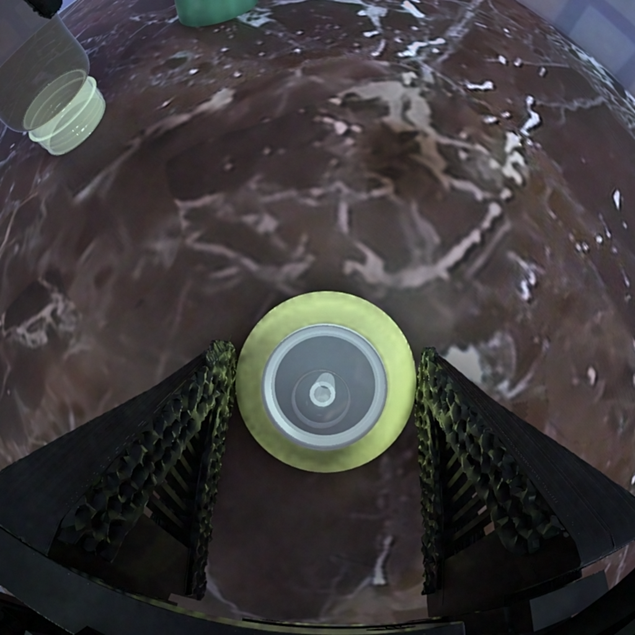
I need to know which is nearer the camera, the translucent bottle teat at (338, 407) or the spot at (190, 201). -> translucent bottle teat at (338, 407)
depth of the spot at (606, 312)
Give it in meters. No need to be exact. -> 0.12
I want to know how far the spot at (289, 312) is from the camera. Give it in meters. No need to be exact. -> 0.10
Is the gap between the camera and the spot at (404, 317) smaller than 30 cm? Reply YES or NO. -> YES
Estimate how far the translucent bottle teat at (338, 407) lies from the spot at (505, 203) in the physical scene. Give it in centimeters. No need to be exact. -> 13
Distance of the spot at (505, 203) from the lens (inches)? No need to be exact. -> 5
